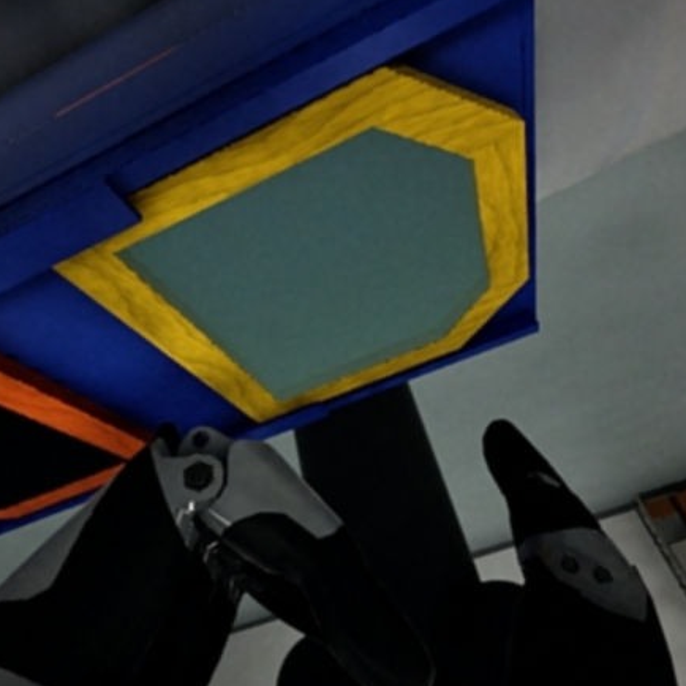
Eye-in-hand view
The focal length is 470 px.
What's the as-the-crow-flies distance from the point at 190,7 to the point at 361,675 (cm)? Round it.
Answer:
about 16 centimetres
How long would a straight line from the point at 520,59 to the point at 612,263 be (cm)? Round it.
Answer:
about 183 centimetres
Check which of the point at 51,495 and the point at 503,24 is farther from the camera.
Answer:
the point at 51,495
